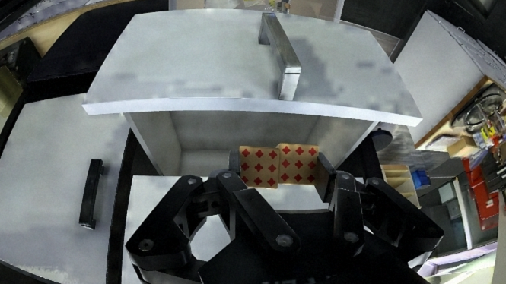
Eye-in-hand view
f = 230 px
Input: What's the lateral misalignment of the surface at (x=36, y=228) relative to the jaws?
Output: 334 millimeters left
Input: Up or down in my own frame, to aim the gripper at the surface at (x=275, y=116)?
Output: down
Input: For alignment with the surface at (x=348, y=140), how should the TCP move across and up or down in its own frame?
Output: 134 millimeters right and 30 millimeters down
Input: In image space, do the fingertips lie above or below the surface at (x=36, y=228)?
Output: above
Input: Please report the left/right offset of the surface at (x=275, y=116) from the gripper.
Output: 41 millimeters right
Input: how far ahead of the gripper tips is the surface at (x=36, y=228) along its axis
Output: 13 millimeters
